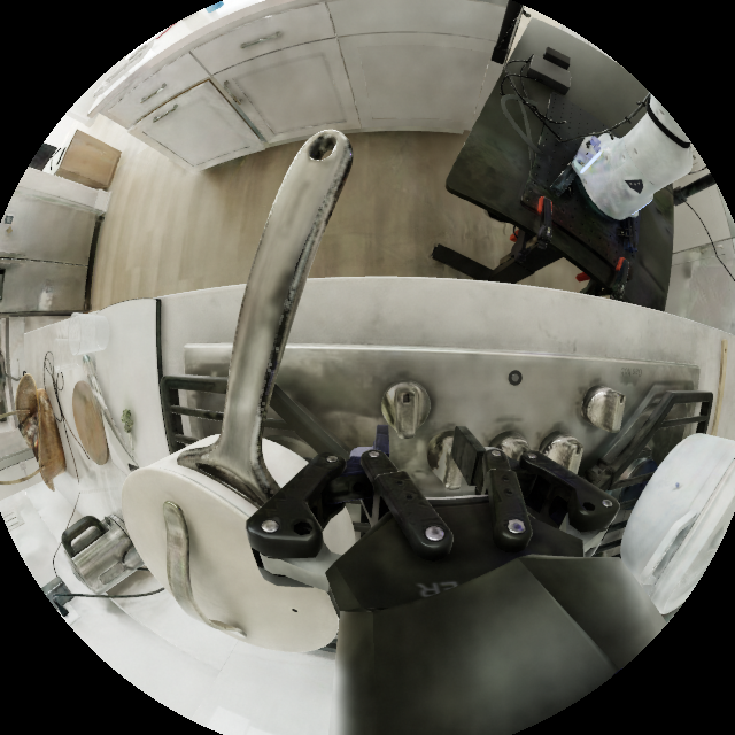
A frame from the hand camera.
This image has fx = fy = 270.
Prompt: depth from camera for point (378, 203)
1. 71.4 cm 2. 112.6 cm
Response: 2

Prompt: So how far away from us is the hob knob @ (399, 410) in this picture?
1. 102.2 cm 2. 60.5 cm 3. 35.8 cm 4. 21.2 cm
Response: 4

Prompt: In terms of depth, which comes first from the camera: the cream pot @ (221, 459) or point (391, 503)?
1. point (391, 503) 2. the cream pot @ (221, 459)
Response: 1

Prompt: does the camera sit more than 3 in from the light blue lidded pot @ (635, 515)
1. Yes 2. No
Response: 1

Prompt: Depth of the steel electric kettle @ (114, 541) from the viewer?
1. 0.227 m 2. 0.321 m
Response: 2

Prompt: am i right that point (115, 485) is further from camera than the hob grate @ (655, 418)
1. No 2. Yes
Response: 2

